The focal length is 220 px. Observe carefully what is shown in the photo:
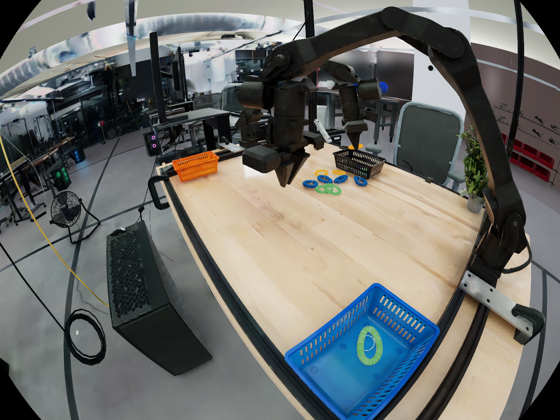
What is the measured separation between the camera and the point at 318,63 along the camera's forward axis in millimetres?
301

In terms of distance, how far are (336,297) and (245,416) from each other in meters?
0.893

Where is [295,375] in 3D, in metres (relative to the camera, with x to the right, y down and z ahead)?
(0.017, 0.185, 0.196)

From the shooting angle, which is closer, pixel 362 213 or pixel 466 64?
pixel 466 64

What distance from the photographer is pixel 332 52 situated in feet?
0.880

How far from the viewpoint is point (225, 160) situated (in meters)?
0.837

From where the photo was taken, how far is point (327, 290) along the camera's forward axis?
0.321 meters

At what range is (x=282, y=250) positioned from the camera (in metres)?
0.405

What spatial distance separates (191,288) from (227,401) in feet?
2.509

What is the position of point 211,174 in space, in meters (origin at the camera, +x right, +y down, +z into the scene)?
(-0.234, -0.121, 0.723)

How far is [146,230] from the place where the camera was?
92.3 centimetres

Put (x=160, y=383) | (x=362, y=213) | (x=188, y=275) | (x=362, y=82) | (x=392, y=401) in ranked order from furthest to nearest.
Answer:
(x=188, y=275)
(x=160, y=383)
(x=362, y=82)
(x=362, y=213)
(x=392, y=401)

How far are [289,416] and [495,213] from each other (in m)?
1.047

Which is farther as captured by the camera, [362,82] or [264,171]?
[362,82]

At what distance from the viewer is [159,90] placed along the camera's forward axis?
0.959 meters

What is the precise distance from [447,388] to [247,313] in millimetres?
286

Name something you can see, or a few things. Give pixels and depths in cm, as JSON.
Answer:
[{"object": "green potted plant", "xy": [475, 203], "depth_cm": 45.5}, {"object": "orange basket", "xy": [213, 160], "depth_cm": 69.4}, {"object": "blue basket", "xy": [326, 372], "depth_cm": 20.9}, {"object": "dark grey table", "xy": [222, 124], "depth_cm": 119.7}, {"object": "black basket", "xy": [354, 167], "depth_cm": 65.6}, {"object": "computer", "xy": [133, 306], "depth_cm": 57.1}]

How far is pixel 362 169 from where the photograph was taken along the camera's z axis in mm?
636
